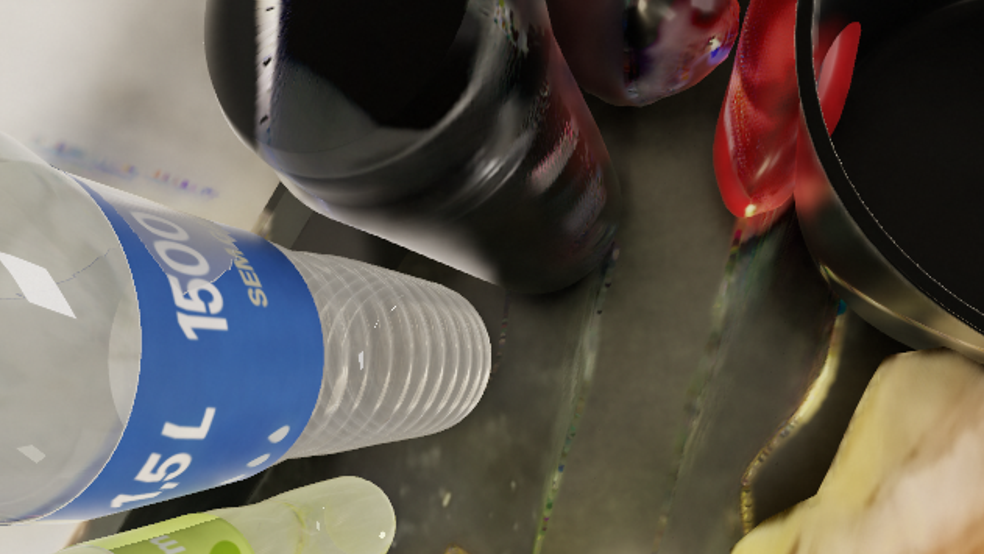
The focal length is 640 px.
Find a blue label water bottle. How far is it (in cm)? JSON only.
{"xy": [39, 411], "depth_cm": 12.7}
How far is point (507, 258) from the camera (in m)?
0.262
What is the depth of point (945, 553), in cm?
20.6
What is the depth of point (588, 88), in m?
0.321
